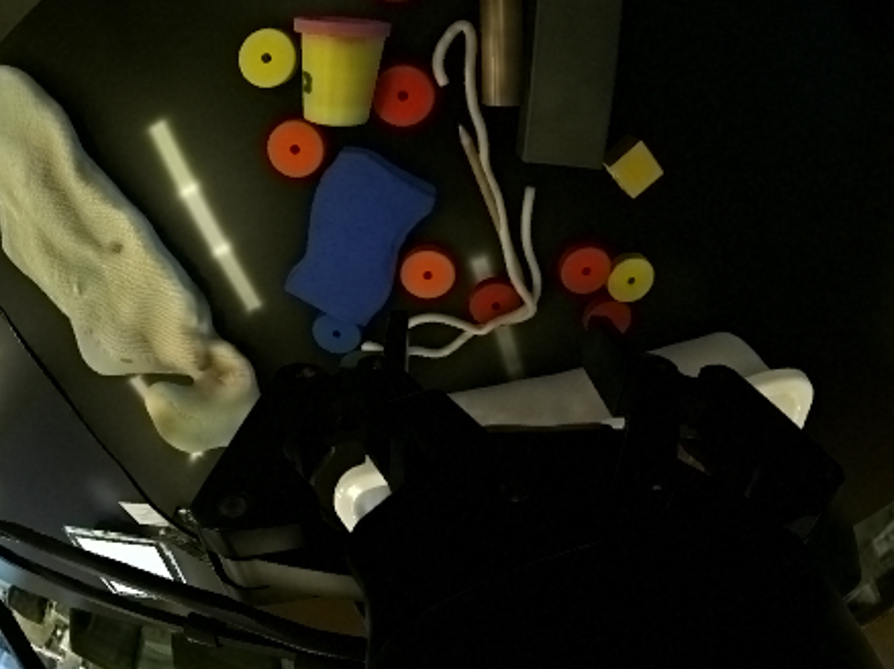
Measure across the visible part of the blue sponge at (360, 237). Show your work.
Actual span ≈ 6.2 cm
Edge pixels: (311, 212), (397, 256)
Apparent span = √((397 − 311)² + (256 − 212)²) = 97 px
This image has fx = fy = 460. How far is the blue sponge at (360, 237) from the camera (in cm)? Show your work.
Depth = focal length × actual span / apparent span = 460 × 6.2 / 97 = 29.4 cm
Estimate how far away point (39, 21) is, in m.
0.216
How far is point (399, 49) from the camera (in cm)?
24.4
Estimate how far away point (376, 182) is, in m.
0.266
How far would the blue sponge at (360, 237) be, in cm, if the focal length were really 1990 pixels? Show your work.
Depth = focal length × actual span / apparent span = 1990 × 6.2 / 97 = 127.2 cm
